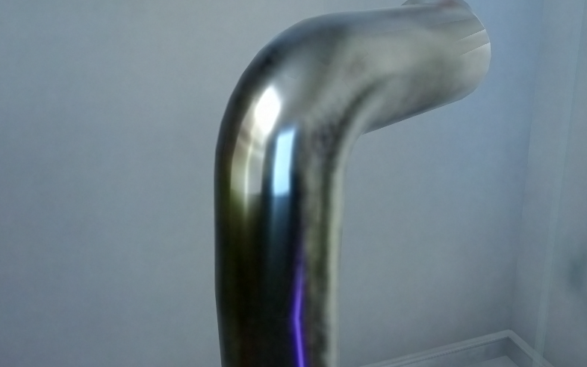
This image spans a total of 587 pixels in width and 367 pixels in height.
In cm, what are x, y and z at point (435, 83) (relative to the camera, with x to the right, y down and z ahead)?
(2.2, -1.6, 10.6)

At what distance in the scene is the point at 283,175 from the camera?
0.086 meters

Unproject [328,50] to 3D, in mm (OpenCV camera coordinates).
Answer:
(5, -18, 89)

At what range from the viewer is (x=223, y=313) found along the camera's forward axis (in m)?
0.098

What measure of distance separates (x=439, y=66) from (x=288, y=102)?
0.106 feet

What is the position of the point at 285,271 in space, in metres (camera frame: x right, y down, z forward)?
(-0.001, 0.012, 0.091)

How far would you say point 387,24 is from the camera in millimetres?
99

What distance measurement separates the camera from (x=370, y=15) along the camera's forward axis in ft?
0.326

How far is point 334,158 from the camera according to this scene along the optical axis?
0.089m

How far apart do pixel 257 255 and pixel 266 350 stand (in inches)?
0.59

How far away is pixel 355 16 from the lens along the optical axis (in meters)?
0.097

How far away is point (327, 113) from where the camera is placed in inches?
3.41

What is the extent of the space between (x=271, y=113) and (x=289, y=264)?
2.1 cm

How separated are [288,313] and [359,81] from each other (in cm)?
3.3

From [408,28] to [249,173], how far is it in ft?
0.116

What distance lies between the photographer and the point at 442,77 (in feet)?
0.354

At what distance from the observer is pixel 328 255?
0.306 feet
